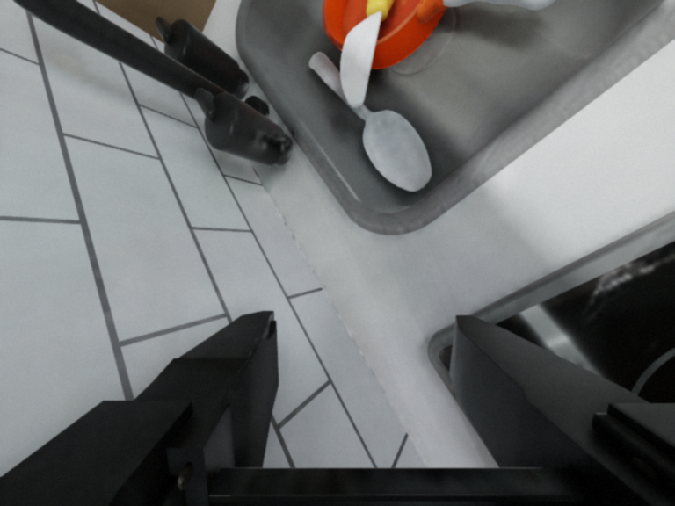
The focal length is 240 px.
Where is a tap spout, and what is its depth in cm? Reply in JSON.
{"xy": [94, 27], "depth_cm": 10.8}
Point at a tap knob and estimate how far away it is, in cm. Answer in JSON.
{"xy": [236, 130], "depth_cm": 13.3}
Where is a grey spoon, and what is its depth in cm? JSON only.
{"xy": [396, 155], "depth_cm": 17.9}
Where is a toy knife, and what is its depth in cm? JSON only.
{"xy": [352, 75], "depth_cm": 15.9}
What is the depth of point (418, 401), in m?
0.133
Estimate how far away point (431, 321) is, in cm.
12.8
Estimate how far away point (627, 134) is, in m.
0.090
